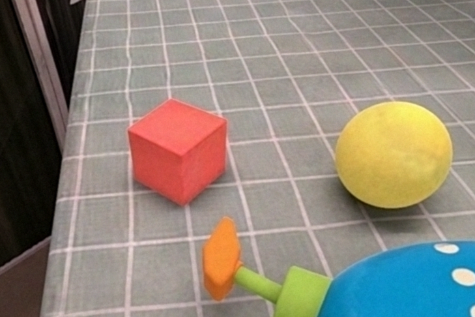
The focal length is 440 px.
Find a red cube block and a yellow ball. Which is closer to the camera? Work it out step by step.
Red cube block: pixel (168, 155), depth: about 27.6 cm
Yellow ball: pixel (412, 158), depth: about 24.5 cm
Comparison: 24.5 < 27.6
Answer: yellow ball
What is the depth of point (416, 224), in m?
0.28
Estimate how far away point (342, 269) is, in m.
0.26
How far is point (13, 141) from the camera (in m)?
0.77
